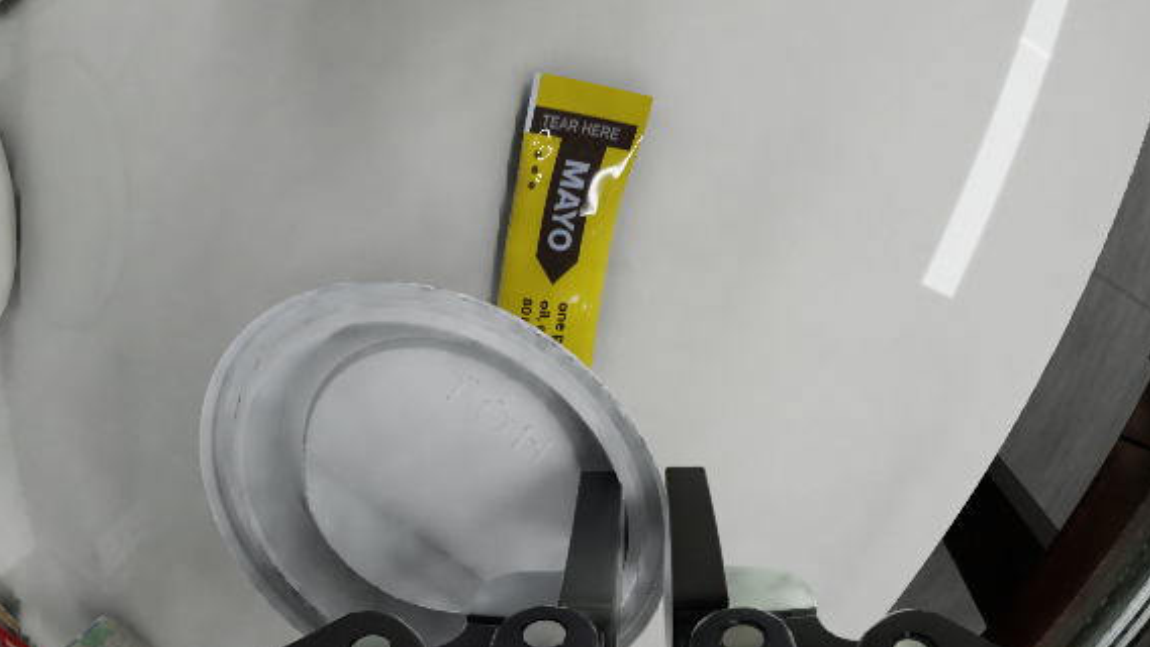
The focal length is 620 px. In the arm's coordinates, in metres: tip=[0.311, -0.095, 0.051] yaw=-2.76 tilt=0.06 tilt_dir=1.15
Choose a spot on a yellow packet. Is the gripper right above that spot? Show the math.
Yellow packet: at (552, 241)
Going straight down, the gripper lands at: (651, 373)
Offset right in the image ~ -0.026 m
Offset up in the image ~ 0.038 m
Image right, in the arm's axes = (cos(yaw), sin(yaw)) = (cos(-2.76), sin(-2.76)) = (-0.928, -0.372)
Image up, in the arm's axes = (-sin(yaw), cos(yaw)) = (0.372, -0.928)
Move = offset right * image right + offset up * image up = -0.026 * (-0.928, -0.372) + 0.038 * (0.372, -0.928) = (0.038, -0.026) m
Goal = tip + move = (0.311, -0.095) + (0.038, -0.026) = (0.349, -0.121) m
Distance to move = sqrt(0.038**2 + (-0.026)**2) = 0.046 m
Lined up (within 0.02 m)? 0.046 >= 0.02, so no
